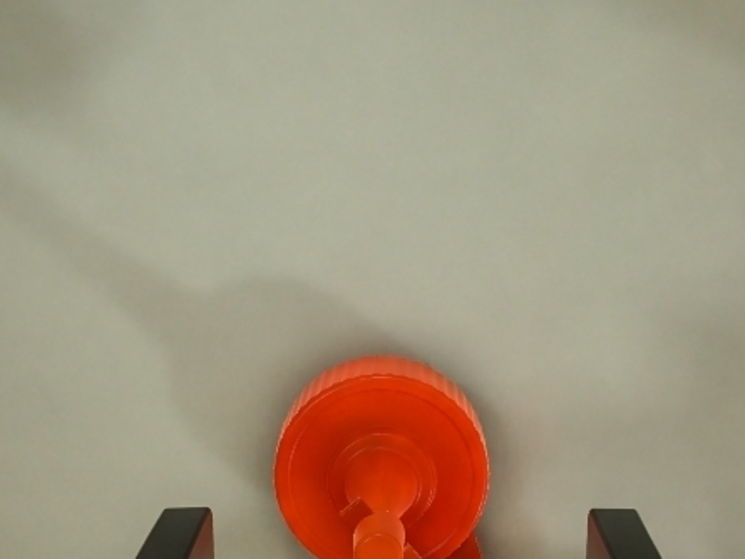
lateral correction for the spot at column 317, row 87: left
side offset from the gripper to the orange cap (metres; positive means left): -0.004
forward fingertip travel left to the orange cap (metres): 0.039
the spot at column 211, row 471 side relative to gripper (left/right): left
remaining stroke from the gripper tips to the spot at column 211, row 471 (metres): 0.057
